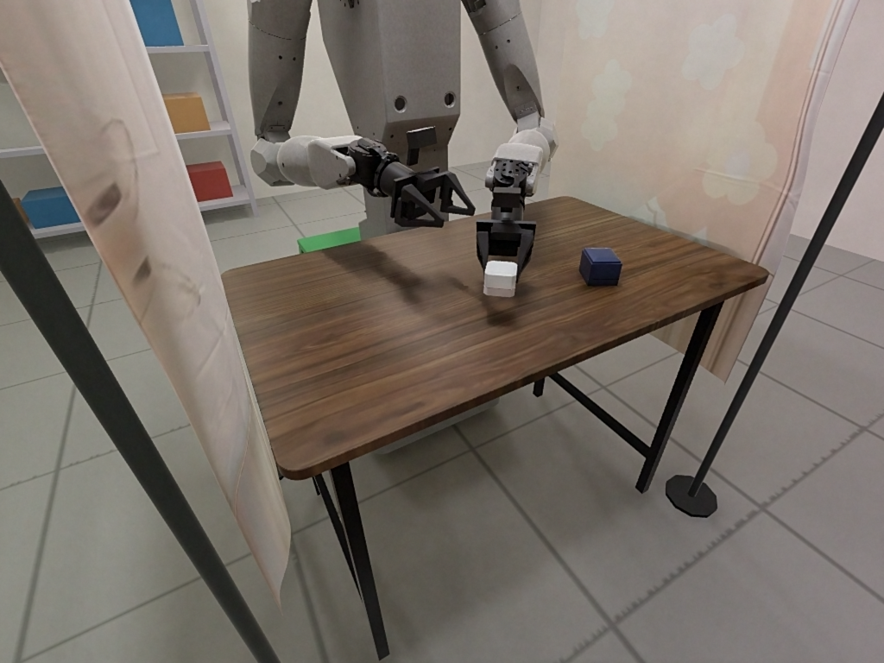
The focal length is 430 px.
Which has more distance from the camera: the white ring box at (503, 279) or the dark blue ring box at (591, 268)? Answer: the dark blue ring box
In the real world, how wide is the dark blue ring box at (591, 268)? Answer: 3.3 in
